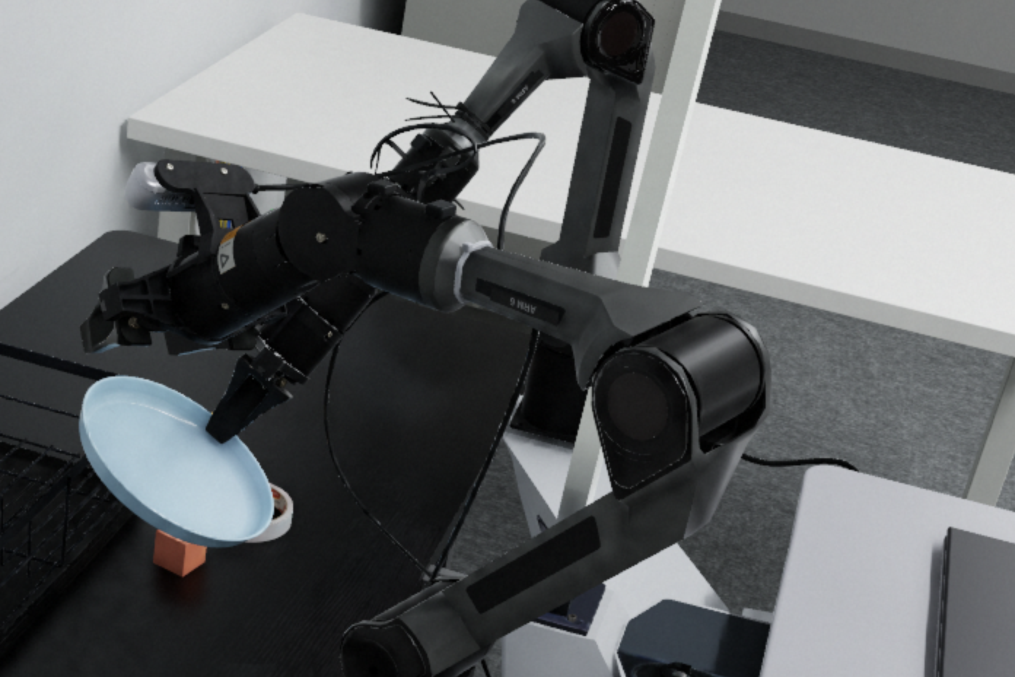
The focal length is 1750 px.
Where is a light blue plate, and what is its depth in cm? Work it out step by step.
Position in the image: (222, 489)
Edges: (88, 388), (253, 536)
Size in the image = √((253 − 88)² + (536 − 388)²) = 222 px
True size ≈ 18.2 cm
Distance = focal length × true size / size in the image = 1750 × 18.2 / 222 = 143.5 cm
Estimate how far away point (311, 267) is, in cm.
107.0
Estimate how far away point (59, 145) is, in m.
2.252
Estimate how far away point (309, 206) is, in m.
1.056
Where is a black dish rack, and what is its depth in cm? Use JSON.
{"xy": [24, 533], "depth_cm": 160.8}
